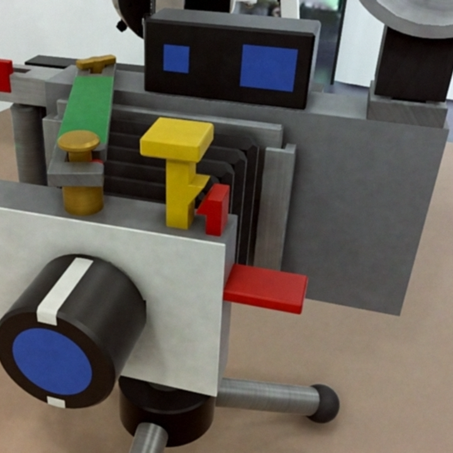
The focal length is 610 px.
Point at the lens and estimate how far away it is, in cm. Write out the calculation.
Location: (99, 329)
Endpoints: (25, 391), (124, 273)
Apparent span = sqrt((124 - 25)^2 + (391 - 273)^2) = 154 px
True span: about 4.1 cm
Depth = focal length * true span / apparent span = 610 * 4.1 / 154 = 16.2 cm
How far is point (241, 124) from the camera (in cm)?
21.0
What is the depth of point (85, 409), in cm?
33.9
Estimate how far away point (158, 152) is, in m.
0.146
